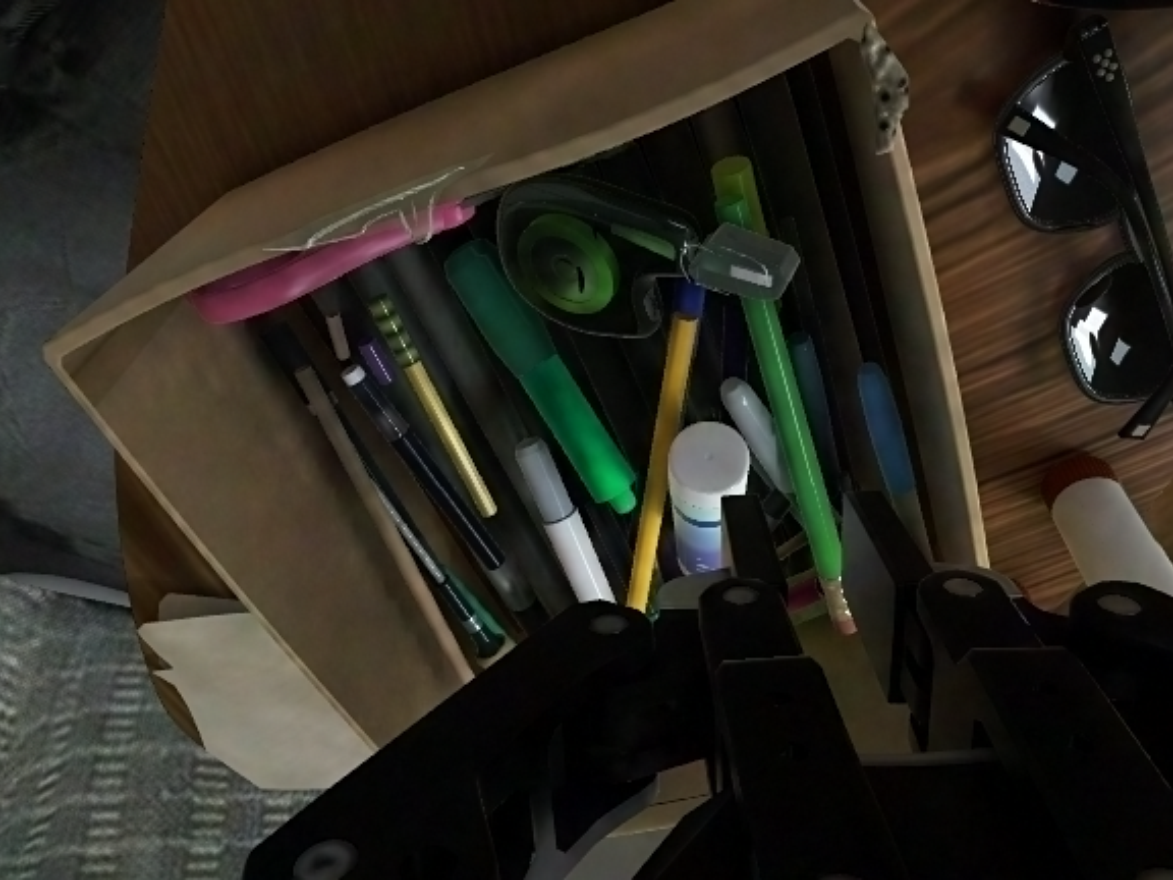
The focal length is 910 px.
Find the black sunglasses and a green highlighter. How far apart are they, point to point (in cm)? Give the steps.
Black sunglasses: pixel (1055, 137), depth ~ 26.1 cm
Green highlighter: pixel (552, 388), depth ~ 27.2 cm
Offset in the image plane ~ 16.2 cm
Depth offset = 27.2 - 26.1 = 1.1 cm
Distance = sqrt(offset in the image plane**2 + depth offset**2) = sqrt(16.2**2 + 1.1**2) = 16.2 cm
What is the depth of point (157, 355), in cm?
25.0
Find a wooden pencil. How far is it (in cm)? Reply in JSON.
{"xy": [328, 424], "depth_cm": 28.1}
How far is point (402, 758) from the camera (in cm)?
9.7
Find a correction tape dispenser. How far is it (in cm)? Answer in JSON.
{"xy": [609, 284], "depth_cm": 24.4}
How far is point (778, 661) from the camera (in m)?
0.10
